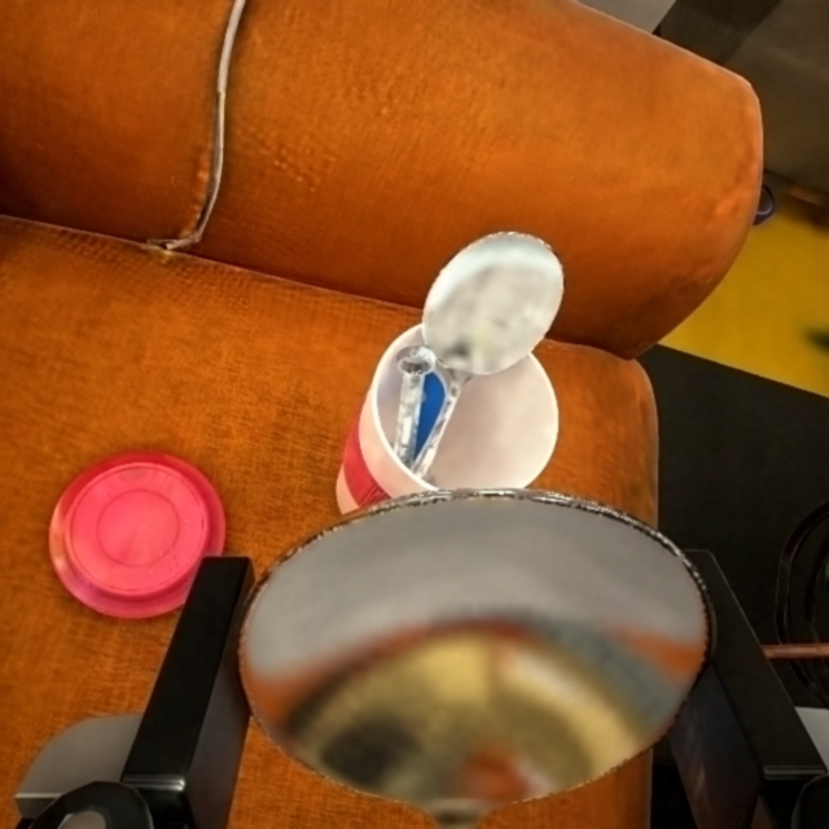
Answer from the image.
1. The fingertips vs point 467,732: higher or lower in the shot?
In the shot, the fingertips appear higher than point 467,732.
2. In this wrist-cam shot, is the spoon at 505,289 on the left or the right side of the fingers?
Hmm, right.
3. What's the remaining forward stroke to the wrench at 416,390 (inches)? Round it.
9 in from the fingertips.
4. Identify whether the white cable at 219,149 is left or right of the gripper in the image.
It's left for the white cable at 219,149.
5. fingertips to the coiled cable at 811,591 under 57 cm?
Yes.
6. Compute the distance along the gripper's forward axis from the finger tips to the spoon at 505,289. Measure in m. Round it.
Roughly 0.23 m ahead of the tips.
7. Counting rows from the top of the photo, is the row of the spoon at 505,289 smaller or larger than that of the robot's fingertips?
The row number is smaller for the spoon at 505,289.
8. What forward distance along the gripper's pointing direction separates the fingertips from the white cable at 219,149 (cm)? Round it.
39 cm more.
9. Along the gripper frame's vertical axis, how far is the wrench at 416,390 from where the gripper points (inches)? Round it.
Shift 4 in down.
